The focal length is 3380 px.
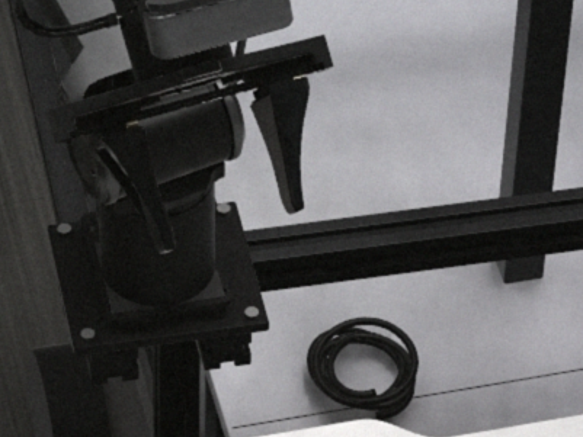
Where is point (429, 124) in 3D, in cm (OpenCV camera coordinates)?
(10.5, -7.2, 258.2)

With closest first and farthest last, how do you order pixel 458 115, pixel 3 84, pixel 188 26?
pixel 188 26
pixel 458 115
pixel 3 84

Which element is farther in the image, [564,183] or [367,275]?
[564,183]

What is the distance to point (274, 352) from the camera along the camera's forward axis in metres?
2.410

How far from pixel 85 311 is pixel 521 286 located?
0.454 metres

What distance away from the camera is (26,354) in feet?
10.334

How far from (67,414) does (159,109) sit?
3.416 ft

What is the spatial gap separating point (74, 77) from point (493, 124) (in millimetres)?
619

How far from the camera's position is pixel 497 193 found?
2.530 m

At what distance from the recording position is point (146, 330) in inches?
82.98

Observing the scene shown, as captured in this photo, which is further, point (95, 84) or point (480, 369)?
point (480, 369)

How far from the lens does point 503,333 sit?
242.8cm

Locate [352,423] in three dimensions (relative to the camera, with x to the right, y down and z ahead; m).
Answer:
(0.038, 0.127, 2.096)

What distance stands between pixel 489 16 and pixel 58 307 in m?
0.688

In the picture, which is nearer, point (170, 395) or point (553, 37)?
point (553, 37)

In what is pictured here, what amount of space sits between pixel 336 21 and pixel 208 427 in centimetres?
35.5

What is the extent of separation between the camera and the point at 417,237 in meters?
2.226

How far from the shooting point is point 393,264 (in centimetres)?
223.5

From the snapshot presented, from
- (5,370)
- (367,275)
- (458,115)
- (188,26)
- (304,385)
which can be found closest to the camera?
(188,26)

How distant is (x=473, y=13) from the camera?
267.4 centimetres

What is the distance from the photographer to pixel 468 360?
2408mm

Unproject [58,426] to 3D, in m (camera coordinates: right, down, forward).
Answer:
(-0.201, 0.179, 2.910)

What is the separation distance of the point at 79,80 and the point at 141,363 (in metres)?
0.609
